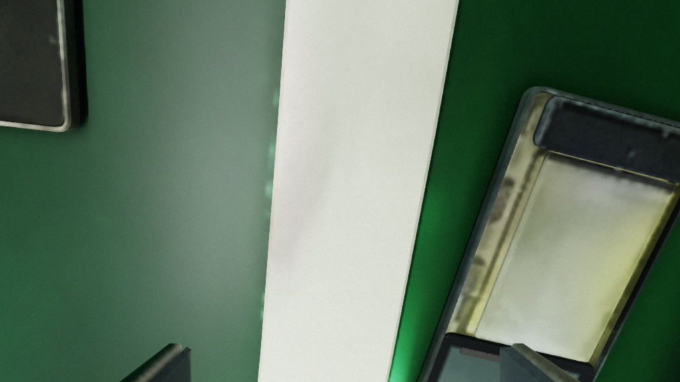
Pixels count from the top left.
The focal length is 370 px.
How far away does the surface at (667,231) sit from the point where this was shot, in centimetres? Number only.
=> 15.5
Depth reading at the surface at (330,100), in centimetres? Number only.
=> 13.2
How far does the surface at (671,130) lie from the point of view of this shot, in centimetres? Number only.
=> 14.4
